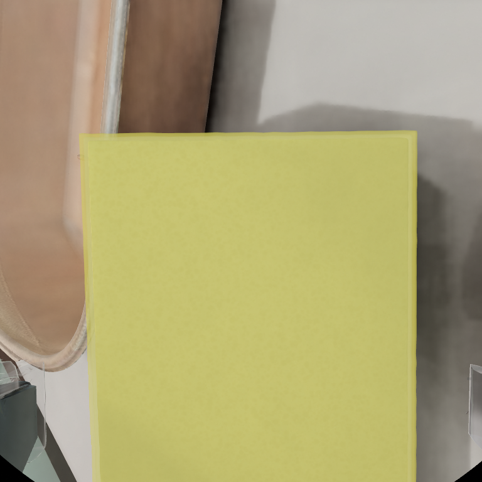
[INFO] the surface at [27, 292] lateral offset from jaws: 0.08 m left
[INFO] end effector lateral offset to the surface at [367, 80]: 0.03 m right
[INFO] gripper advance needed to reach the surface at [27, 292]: 0.12 m
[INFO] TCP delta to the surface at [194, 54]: 0.02 m left, 0.08 m up, 0.07 m forward
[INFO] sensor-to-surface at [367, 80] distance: 0.16 m
